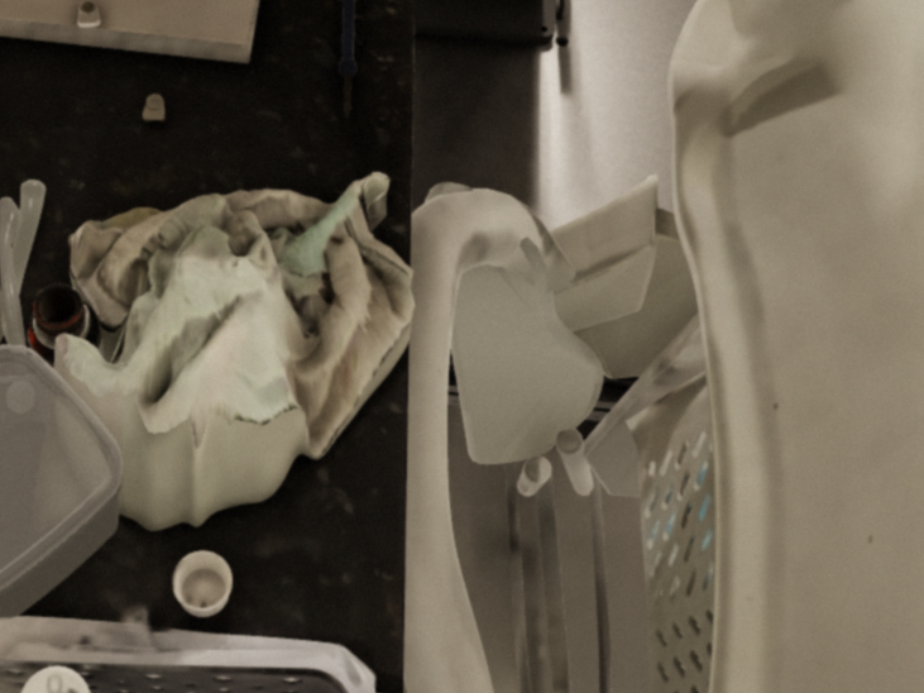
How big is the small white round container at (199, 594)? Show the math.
Actual span ≈ 2.5 cm
Edge pixels: (180, 605), (224, 561)
Span in pixels = √((224 − 180)² + (605 − 561)²) = 62 px
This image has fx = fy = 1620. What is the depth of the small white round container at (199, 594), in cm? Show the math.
Distance = focal length × actual span / span in pixels = 1620 × 2.5 / 62 = 65.3 cm
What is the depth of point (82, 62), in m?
0.82
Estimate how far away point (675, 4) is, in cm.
161.0
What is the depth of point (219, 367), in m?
0.66
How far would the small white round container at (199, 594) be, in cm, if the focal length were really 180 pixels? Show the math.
Distance = focal length × actual span / span in pixels = 180 × 2.5 / 62 = 7.3 cm
